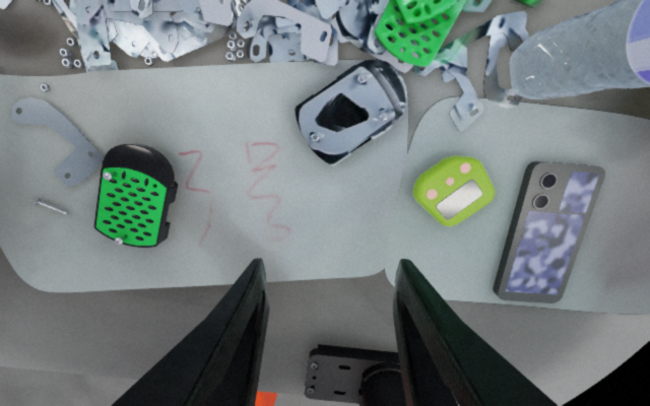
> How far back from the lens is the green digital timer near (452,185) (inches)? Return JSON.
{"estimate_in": 10.9}
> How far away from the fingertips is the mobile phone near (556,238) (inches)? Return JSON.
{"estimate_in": 12.4}
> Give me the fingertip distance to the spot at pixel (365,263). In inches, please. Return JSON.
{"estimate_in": 8.6}
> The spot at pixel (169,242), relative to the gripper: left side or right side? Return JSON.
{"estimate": "left"}
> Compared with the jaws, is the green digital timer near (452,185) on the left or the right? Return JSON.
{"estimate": "right"}
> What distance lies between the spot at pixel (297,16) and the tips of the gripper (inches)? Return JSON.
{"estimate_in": 9.3}
